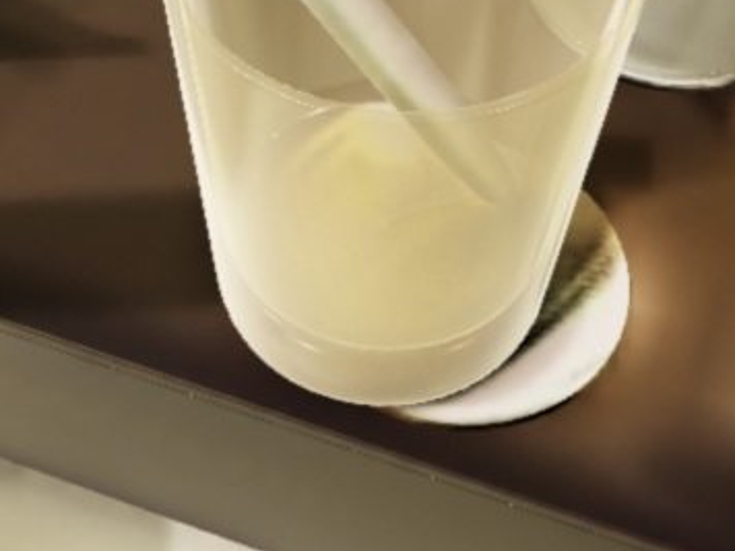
### How far is the point at (19, 533) from me, looking through this camera (inches)?
~12.2 inches

### How far back from the lens is the point at (696, 100) (inches)?
~11.3 inches

### which one is more distant the point at (444, 409) or the point at (647, 114)
the point at (647, 114)

### How far away does the point at (318, 469) sit from the point where this was shot (inches)?
~10.1 inches

### distance the point at (444, 409) and the point at (696, 100)
Report lengths in inches.
~4.0 inches

### Depth to the point at (541, 335), please. Report lengths in inches.
~9.9 inches

### Based on this photo, what's the distance between the point at (318, 469) and the point at (19, 533) (inches)?
~3.8 inches

### From this vantage point, how far off is the point at (71, 91) (inches)?
~11.2 inches

